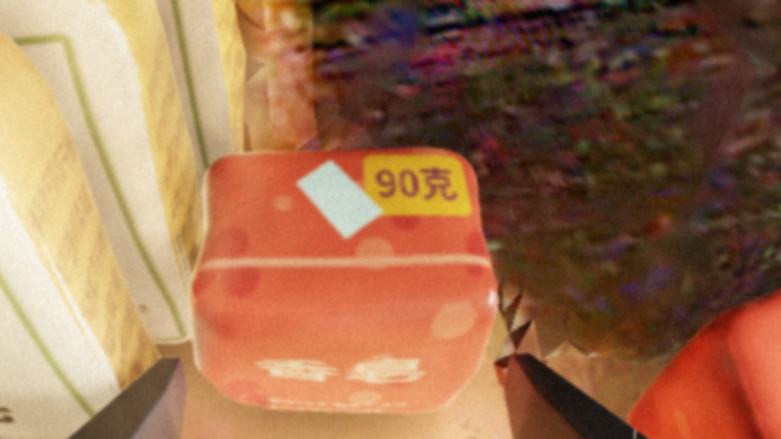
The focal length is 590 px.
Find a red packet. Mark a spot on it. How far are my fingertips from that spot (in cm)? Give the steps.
Where the fingertips would meet: pixel (348, 379), depth ≈ 11.9 cm
Red packet: pixel (389, 239), depth ≈ 12.2 cm
Forward = object depth − fingertip depth = 12.2 − 11.9 = 0.3 cm
Right of the fingertips ≈ 0.9 cm
Down from the fingertips ≈ -2.9 cm
Straight-line distance = √(forward² + right² + down²) = √(0.3² + 0.9² + (-2.9)²) = 3.1 cm
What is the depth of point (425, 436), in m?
0.151
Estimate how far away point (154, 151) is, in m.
0.106
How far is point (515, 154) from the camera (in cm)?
14.9
